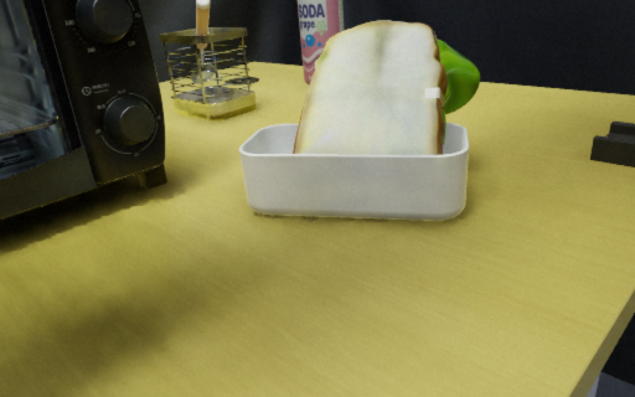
distance camera to the spot at pixel <216, 185> (centimetres): 42
closer one (the silver wire basket seen at <218, 97>, the spot at pixel <94, 357>): spot at pixel <94, 357>
the white rectangular dish seen at <279, 192>/the spot at pixel <249, 10> closer to camera: white rectangular dish seen at <279, 192>
range offset the spot at pixel <532, 30> behind the long-handled utensil seen at <204, 24> (centimetres): 52
depth of the spot at pixel <558, 45> (centimetres): 104
